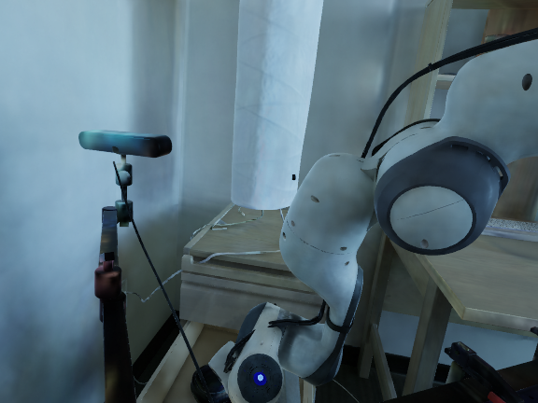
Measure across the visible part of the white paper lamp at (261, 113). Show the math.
Actual size ≈ 22.1 cm
Opposite edges: (234, 110), (307, 120)
Size in the image = √((307 - 234)² + (120 - 110)²) = 74 px
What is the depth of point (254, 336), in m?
0.585
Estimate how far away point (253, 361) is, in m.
0.538
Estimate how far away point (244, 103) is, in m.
0.959
